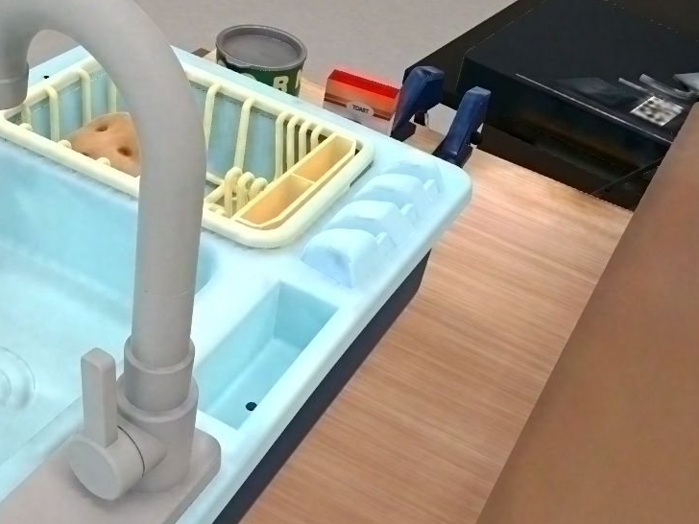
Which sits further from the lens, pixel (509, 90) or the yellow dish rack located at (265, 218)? Pixel (509, 90).
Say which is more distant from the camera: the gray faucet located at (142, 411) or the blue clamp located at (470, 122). The blue clamp.
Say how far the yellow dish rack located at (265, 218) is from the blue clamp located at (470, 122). 260 mm.
